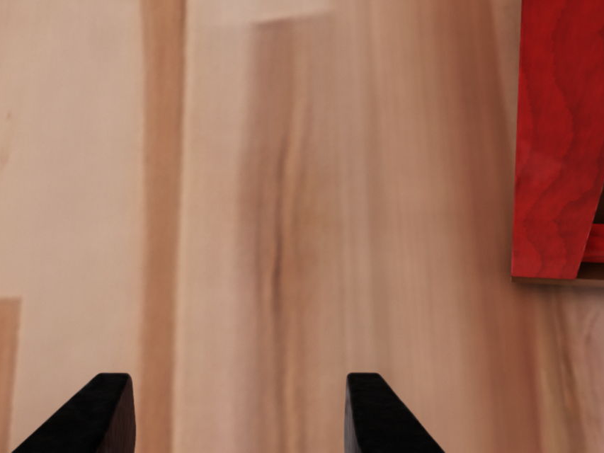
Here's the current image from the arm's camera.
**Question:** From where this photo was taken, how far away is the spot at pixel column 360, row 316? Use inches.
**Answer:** 8.1

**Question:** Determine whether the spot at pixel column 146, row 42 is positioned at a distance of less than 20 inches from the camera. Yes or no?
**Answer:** Yes

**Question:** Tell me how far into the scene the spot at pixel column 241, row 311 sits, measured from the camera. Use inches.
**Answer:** 8.4

